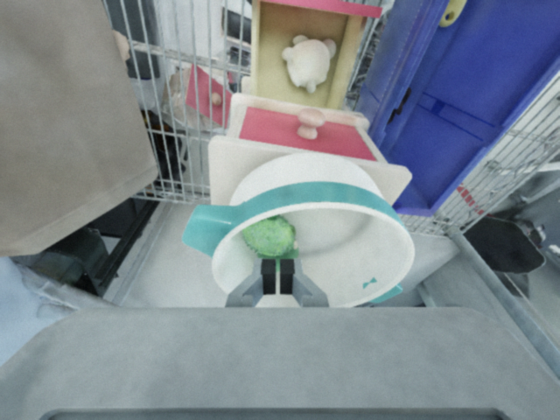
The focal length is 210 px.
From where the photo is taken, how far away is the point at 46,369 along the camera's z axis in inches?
3.00

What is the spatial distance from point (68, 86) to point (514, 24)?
48.3cm

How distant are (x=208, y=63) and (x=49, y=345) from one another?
13.20 inches

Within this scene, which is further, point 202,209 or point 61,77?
point 61,77

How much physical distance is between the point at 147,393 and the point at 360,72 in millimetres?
875

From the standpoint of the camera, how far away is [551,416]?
2.56 inches

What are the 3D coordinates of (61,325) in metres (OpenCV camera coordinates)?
(-0.092, 0.049, 0.090)

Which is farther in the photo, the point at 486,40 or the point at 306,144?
the point at 486,40

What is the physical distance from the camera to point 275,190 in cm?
11.1

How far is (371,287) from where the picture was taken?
16.5cm

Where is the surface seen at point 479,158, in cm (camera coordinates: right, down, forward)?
(23.1, -5.9, 24.8)

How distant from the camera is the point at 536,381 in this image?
0.240ft

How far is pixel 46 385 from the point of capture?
0.237ft

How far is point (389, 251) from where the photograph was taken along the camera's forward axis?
153 mm

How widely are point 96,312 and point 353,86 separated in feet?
2.81

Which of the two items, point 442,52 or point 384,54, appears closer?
point 384,54

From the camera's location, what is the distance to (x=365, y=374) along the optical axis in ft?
0.25
